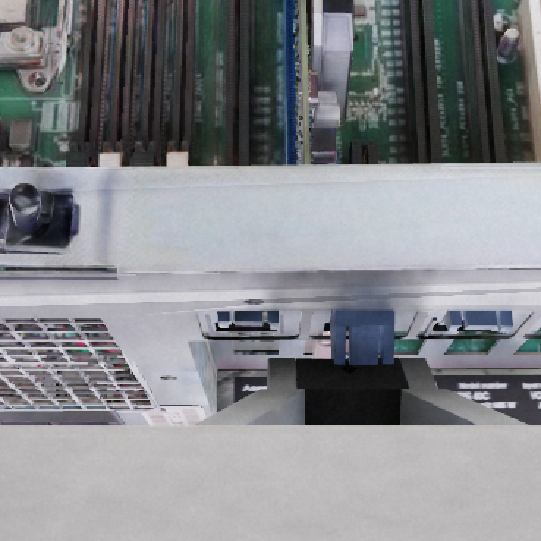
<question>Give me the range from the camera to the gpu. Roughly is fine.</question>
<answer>25cm</answer>
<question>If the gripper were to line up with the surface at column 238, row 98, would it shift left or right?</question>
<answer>left</answer>
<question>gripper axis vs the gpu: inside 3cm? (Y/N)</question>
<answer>N</answer>
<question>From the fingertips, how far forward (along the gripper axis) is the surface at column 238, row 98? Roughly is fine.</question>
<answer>15cm</answer>
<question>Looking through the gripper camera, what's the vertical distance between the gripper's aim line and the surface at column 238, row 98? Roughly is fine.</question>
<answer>up: 4cm</answer>
